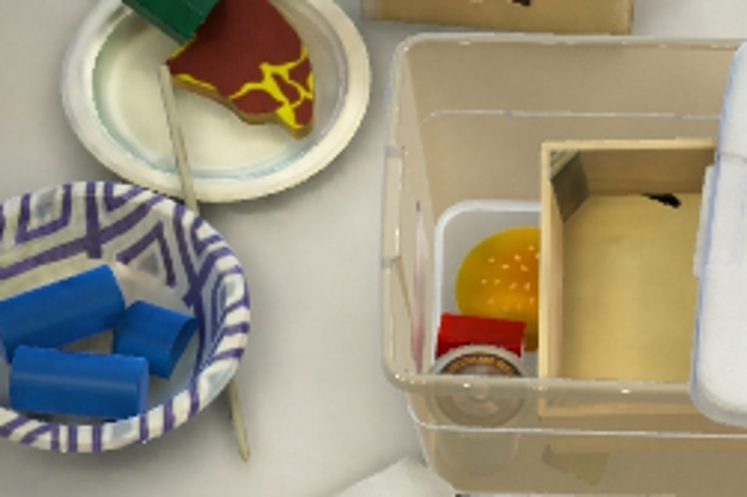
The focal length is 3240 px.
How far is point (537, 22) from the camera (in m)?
1.640
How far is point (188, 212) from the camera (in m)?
1.529
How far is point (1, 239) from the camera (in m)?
1.525
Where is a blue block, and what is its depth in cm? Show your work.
Location: (52, 319)
Endpoints: (47, 285), (68, 344)
Span in pixels = sqrt((68 - 47)**2 + (344 - 285)**2) = 63 px
True span ~ 2.9 cm
Distance from the camera = focal length * true span / span in pixels = 3240 * 2.9 / 63 = 149.1 cm
